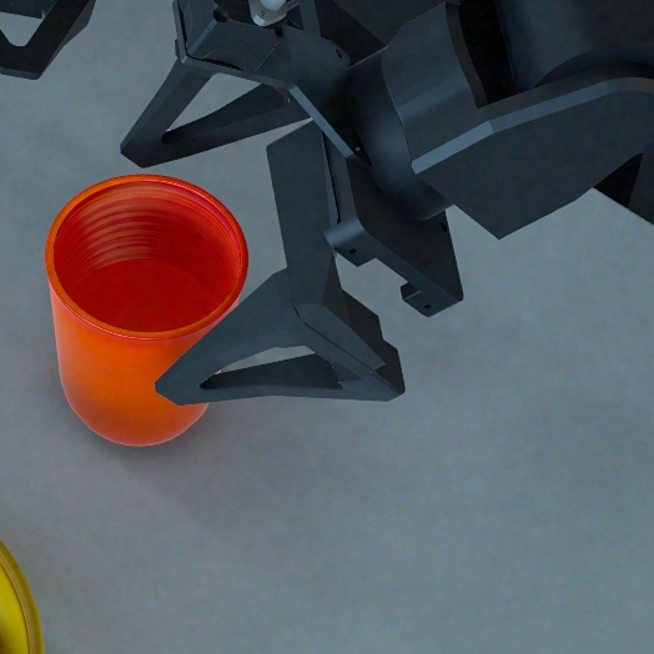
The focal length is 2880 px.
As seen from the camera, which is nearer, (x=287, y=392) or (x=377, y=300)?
(x=287, y=392)

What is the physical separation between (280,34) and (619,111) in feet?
0.359

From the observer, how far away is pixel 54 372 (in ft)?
3.476

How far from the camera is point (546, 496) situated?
1049 millimetres

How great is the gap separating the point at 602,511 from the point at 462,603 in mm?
66

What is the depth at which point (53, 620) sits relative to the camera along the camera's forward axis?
1.002m

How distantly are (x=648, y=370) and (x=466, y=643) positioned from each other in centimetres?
14.0

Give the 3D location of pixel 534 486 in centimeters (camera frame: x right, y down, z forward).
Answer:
(7.6, 5.8, 105.1)

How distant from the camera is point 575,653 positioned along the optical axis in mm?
1013

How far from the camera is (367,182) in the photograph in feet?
3.054

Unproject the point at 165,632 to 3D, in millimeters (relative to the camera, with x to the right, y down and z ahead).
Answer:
(-56, 106, 1003)

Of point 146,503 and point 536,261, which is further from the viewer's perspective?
point 536,261

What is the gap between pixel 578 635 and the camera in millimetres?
1017

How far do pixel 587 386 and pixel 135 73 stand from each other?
0.222 m

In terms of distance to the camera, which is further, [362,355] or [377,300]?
[377,300]

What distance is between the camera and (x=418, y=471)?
3.445ft

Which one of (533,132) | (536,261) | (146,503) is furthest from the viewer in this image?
(536,261)

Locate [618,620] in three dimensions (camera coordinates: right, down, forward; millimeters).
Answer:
(103, 104, 1022)

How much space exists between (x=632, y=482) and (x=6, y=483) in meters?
0.227

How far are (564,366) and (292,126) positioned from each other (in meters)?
0.149

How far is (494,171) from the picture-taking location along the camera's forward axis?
919mm

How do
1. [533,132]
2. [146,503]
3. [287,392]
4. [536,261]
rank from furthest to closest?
[536,261], [146,503], [287,392], [533,132]

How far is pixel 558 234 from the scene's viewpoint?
1117 millimetres
